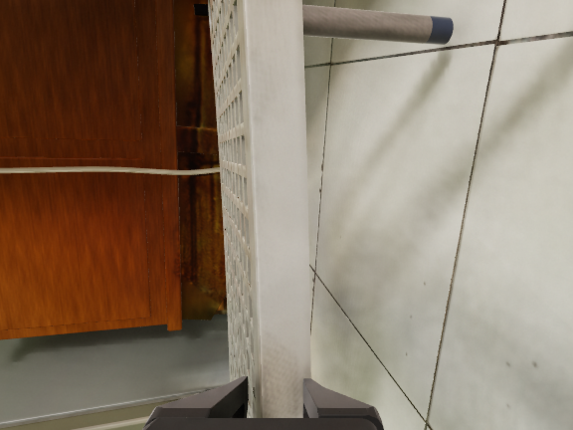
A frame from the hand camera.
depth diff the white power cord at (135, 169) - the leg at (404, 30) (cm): 53.8
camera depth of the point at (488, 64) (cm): 34.8
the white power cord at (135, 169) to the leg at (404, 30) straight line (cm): 69.6
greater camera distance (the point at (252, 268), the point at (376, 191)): point at (376, 191)
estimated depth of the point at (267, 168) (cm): 17.0
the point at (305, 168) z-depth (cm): 17.3
